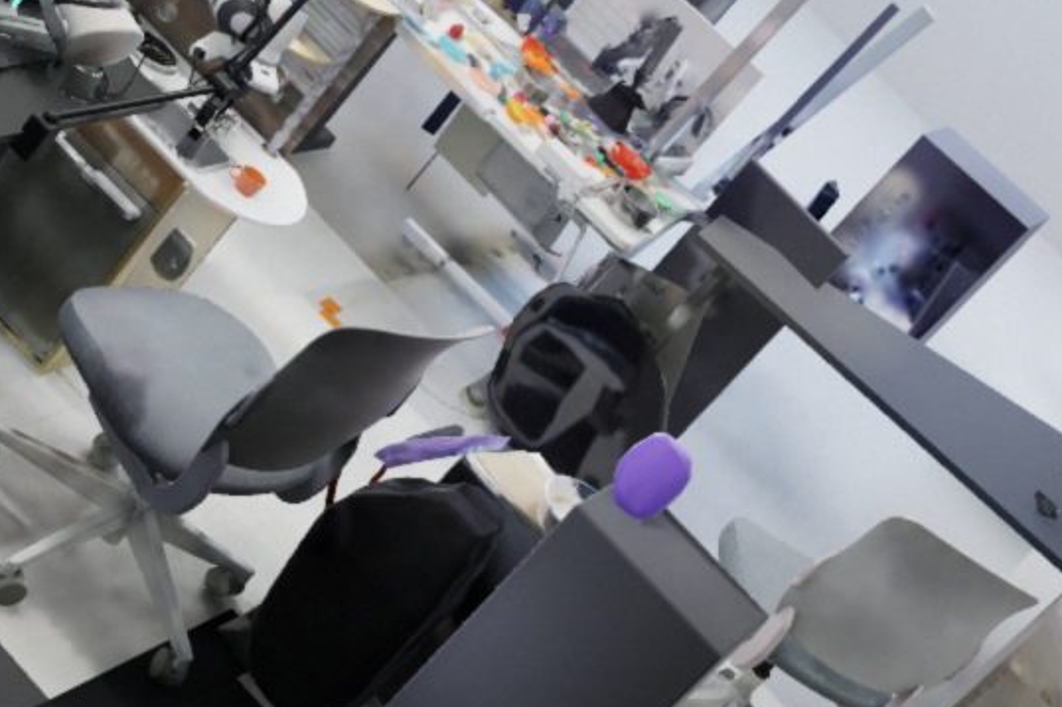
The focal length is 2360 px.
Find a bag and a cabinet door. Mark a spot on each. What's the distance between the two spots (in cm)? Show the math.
Bag: at (322, 662), depth ~ 444.8 cm
Cabinet door: at (56, 249), depth ~ 476.9 cm
Gap in the image plane ~ 97.4 cm
Depth gap = 476.9 - 444.8 = 32.1 cm
Distance = sqrt(gap in the image plane**2 + depth gap**2) = sqrt(97.4**2 + 32.1**2) = 102.6 cm
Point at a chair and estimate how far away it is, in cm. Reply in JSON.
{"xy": [881, 589], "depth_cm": 503.9}
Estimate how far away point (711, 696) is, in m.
5.41
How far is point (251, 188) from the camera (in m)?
4.71
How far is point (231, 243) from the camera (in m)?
5.83
